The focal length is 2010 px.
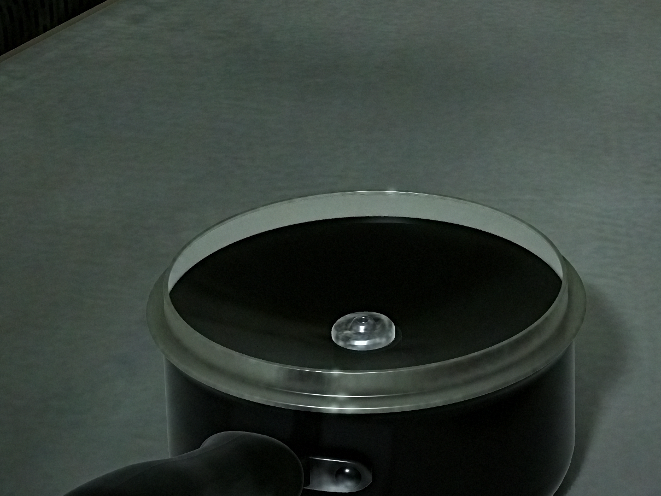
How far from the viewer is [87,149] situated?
1.01m

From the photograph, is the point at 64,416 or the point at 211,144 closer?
the point at 64,416

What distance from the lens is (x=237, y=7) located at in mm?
1189

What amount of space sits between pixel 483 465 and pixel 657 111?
0.41 meters

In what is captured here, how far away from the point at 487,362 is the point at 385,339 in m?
0.06

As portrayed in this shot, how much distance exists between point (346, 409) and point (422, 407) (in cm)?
2.4

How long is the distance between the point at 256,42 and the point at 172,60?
0.05 m

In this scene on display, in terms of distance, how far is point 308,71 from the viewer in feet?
3.58

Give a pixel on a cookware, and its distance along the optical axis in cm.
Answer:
(406,284), 73.0 cm

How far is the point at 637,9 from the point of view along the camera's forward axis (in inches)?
45.74

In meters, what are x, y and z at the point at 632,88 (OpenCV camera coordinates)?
(0.158, -0.083, 1.052)

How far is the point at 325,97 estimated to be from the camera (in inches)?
41.64

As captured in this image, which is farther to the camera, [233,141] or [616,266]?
[233,141]

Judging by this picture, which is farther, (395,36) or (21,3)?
(21,3)

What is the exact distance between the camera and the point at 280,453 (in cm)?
60.8

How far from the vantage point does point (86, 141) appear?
3.331 feet

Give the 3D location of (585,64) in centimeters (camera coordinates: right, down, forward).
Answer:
(13.8, -9.9, 108.6)

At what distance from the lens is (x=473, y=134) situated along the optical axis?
39.57 inches
